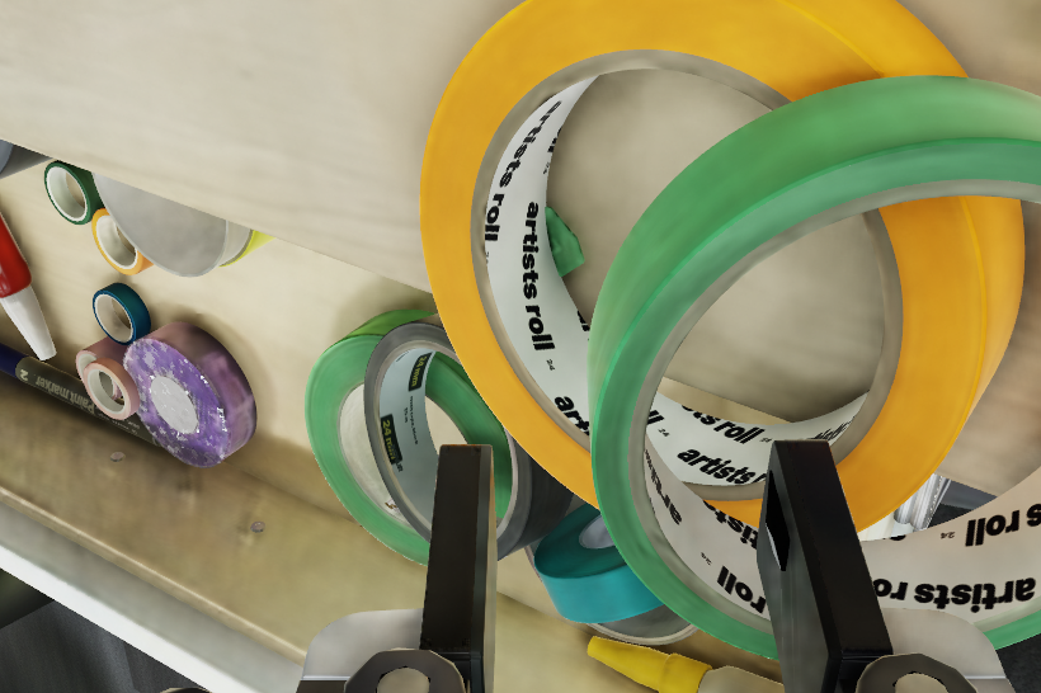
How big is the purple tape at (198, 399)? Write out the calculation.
Real size ≈ 7.1 cm
Edge pixels: (150, 333), (230, 454)
Size in the image = √((230 − 150)² + (454 − 333)²) = 145 px
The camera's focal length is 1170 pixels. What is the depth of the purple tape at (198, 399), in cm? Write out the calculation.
Depth = focal length × real size / size in the image = 1170 × 7.1 / 145 = 57.3 cm
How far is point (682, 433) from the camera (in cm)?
23.2
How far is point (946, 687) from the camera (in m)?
0.11
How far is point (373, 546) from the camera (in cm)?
57.9
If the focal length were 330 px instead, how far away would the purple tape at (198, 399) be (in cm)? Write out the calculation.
Depth = focal length × real size / size in the image = 330 × 7.1 / 145 = 16.2 cm
